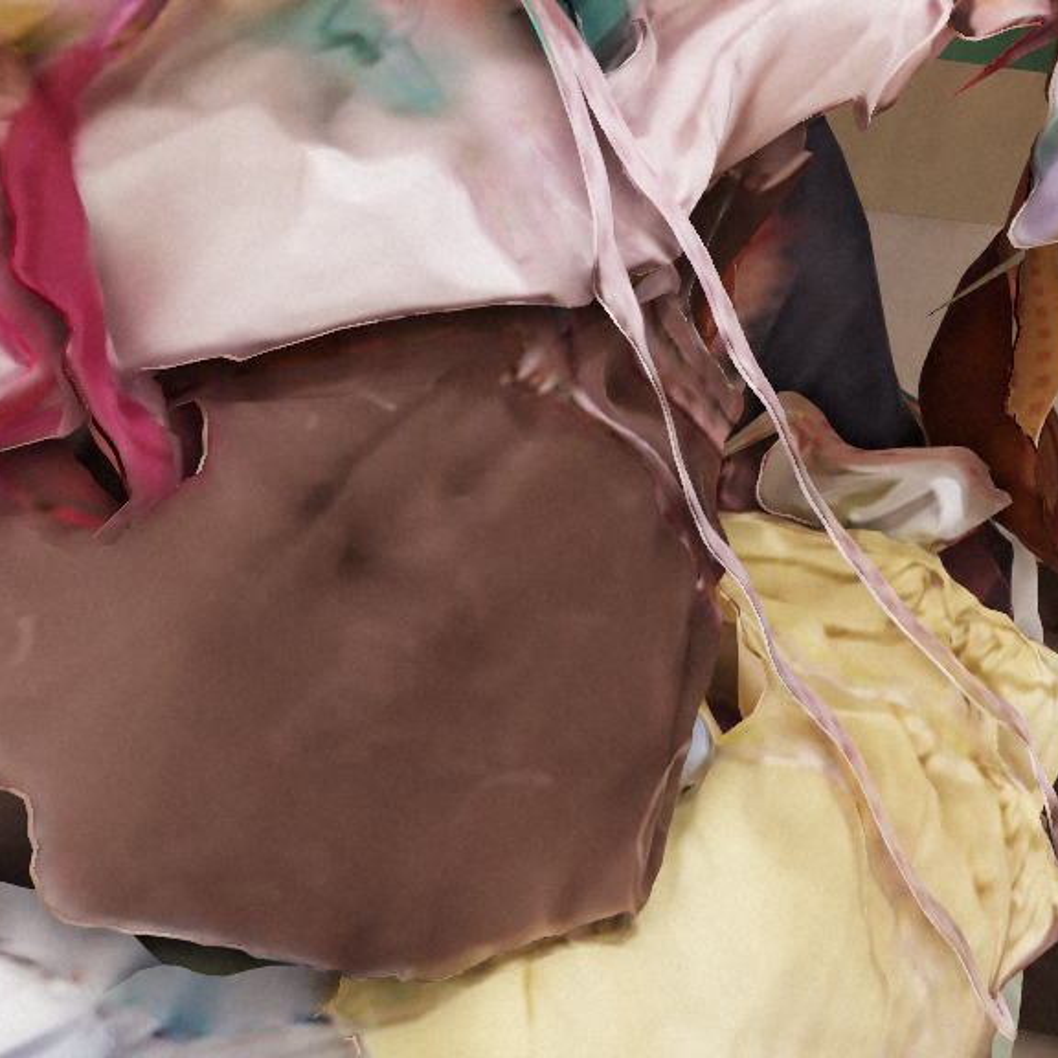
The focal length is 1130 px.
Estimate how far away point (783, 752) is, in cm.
38.6
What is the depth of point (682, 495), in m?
0.343
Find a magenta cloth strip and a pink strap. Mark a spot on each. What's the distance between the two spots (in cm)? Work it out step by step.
Magenta cloth strip: at (61, 281), depth: about 25.1 cm
Pink strap: at (627, 316), depth: about 30.7 cm
Gap in the image plane: about 12.3 cm
Depth gap = 30.7 - 25.1 = 5.6 cm
Straight-line distance = sqrt(gap in the image plane^2 + depth gap^2) = sqrt(12.3^2 + 5.6^2) = 13.5 cm
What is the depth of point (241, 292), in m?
0.276
